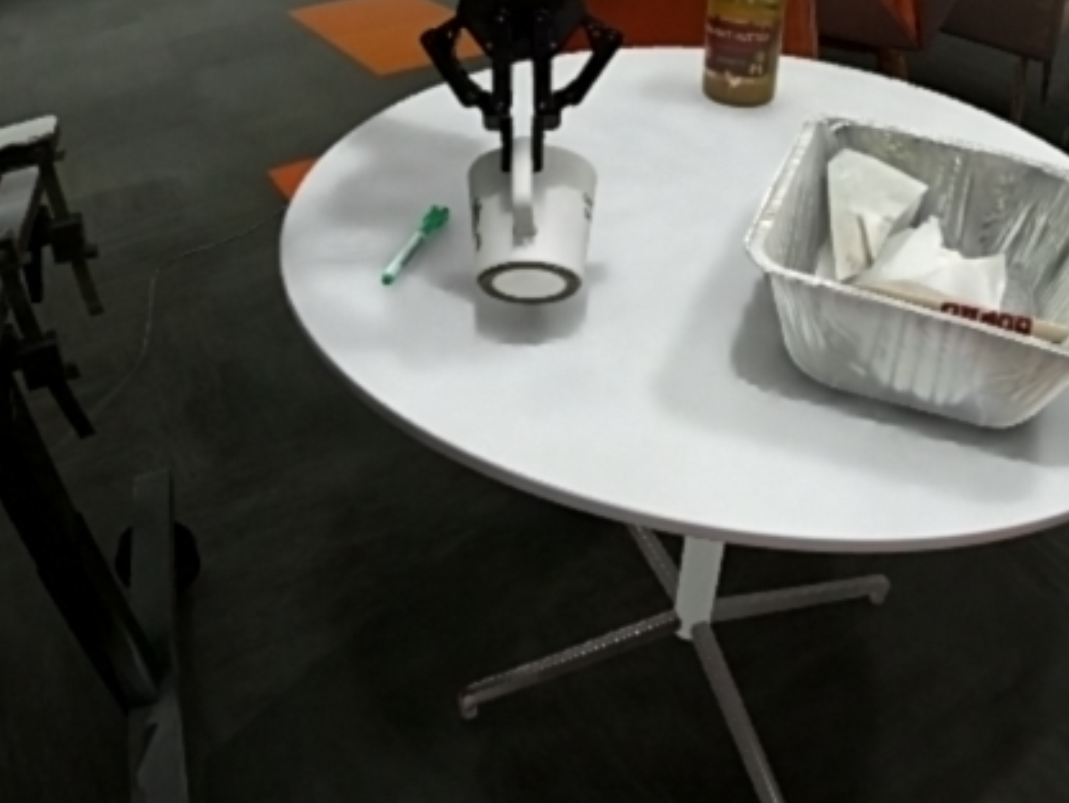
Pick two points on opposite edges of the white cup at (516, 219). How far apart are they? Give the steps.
True size ≈ 8.3 cm
Edge pixels: (472, 213), (589, 229)
Size in the image = √((589 − 472)² + (229 − 213)²) = 118 px
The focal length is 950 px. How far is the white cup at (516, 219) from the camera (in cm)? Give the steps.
Depth = focal length × true size / size in the image = 950 × 8.3 / 118 = 66.8 cm
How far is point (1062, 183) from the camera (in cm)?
71.8
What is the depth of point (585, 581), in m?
1.499
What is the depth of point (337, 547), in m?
1.537
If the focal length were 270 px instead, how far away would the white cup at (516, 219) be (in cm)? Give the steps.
Depth = focal length × true size / size in the image = 270 × 8.3 / 118 = 19.0 cm
